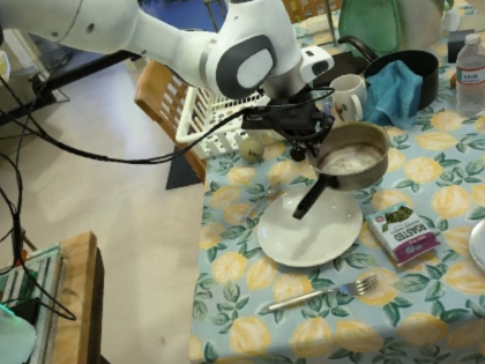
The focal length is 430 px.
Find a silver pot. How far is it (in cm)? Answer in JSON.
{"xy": [366, 142], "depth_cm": 90.2}
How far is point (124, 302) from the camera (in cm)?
192.2
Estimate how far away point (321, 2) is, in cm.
189.8
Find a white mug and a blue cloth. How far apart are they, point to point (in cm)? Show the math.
White mug: at (345, 110), depth ≈ 112.3 cm
Blue cloth: at (388, 91), depth ≈ 102.8 cm
Gap across the image ≈ 8.6 cm
Depth gap = 112.3 - 102.8 = 9.5 cm
Total distance = √(gap across the image² + depth gap²) = √(8.6² + 9.5²) = 12.8 cm
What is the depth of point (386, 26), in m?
1.260
